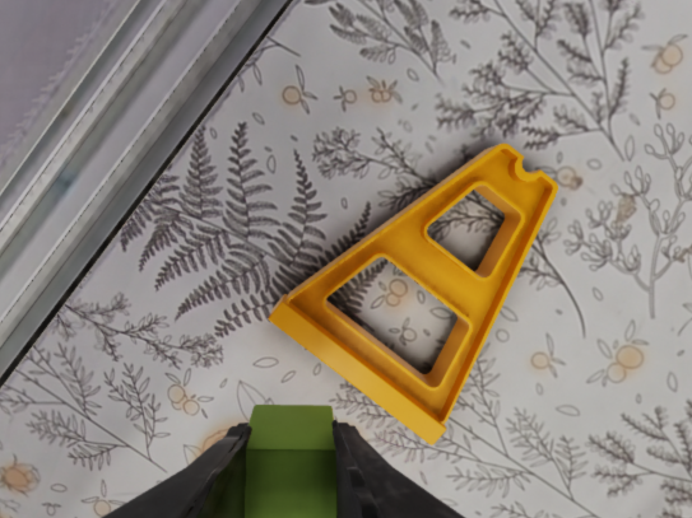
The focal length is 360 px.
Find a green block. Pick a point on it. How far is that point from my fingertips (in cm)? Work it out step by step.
Where the fingertips would meet: at (290, 420), depth ≈ 10.7 cm
Green block: at (303, 456), depth ≈ 9.5 cm
Forward = object depth - fingertip depth = 9.5 - 10.7 = -1.2 cm
Right of the fingertips ≈ 0.4 cm
Down from the fingertips ≈ 0.3 cm
Total distance = sqrt(forward^2 + right^2 + down^2) = sqrt((-1.2)^2 + 0.4^2 + 0.3^2) = 1.3 cm
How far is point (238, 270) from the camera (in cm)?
18.0
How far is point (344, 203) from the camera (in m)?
0.176
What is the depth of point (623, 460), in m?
0.181
